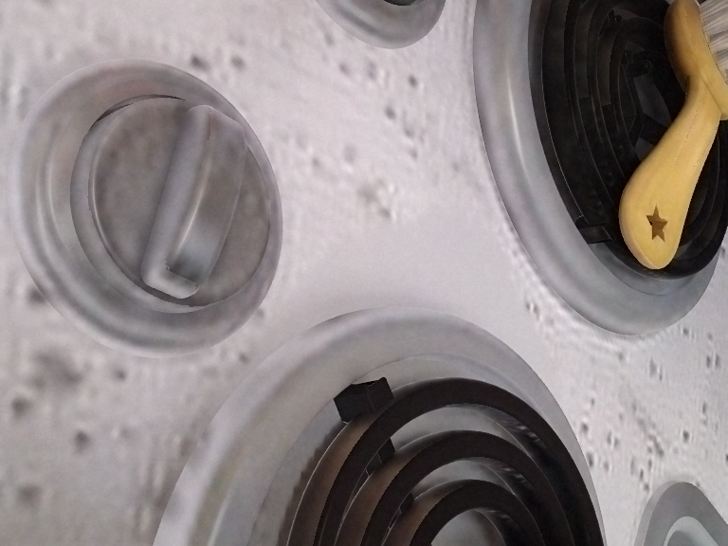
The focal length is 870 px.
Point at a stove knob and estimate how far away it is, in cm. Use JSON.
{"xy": [156, 190], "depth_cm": 14.7}
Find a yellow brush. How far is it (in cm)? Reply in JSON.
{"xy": [705, 23], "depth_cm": 26.3}
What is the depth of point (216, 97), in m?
0.17
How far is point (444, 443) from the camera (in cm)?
17.7
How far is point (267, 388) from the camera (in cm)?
16.3
